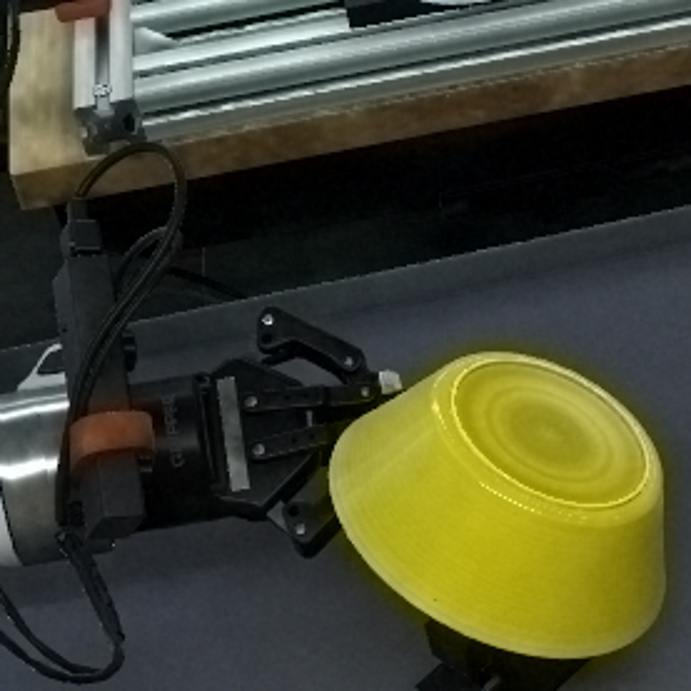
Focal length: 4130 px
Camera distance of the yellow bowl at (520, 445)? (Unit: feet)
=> about 6.5 ft
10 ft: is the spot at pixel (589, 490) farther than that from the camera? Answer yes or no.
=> no
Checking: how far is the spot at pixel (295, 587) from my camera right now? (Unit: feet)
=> about 7.1 ft
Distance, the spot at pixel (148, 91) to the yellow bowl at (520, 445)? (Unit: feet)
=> about 1.8 ft
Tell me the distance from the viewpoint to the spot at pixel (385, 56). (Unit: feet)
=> about 8.0 ft
